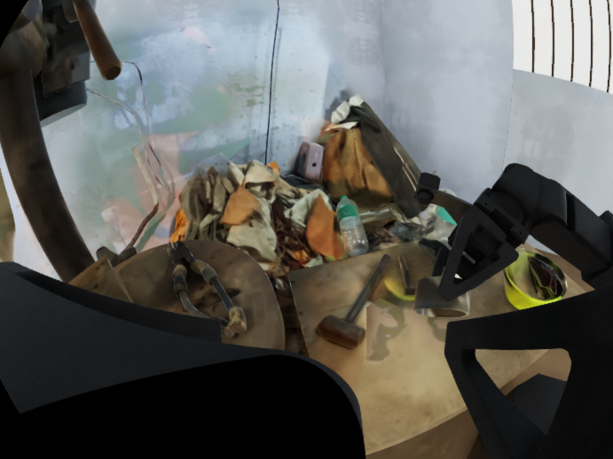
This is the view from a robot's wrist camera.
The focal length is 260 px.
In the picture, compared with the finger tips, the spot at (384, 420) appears lower.
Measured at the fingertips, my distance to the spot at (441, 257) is 0.231 m.
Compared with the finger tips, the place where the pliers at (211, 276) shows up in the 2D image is higher.
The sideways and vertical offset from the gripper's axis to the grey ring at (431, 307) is 0.082 m to the right and 0.025 m down.
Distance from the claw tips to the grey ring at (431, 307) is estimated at 0.150 m.
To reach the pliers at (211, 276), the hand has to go left.
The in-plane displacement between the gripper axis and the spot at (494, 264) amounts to 0.140 m to the right and 0.011 m up.
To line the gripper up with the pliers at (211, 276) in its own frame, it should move 0.158 m to the left and 0.015 m down.
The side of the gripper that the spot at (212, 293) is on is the left.
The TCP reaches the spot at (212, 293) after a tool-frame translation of 0.157 m to the left, 0.038 m down and 0.205 m forward.
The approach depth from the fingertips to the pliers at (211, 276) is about 0.206 m.
